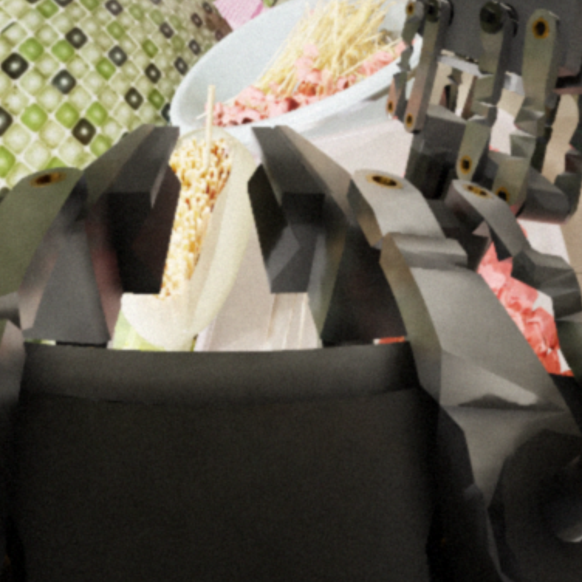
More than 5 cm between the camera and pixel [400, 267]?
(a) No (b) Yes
(a)
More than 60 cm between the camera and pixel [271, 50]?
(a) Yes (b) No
(b)
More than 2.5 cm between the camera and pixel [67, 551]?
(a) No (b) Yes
(a)
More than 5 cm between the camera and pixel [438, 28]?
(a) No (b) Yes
(b)
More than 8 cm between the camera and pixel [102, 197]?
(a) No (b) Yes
(a)
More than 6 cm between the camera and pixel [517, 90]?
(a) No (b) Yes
(b)
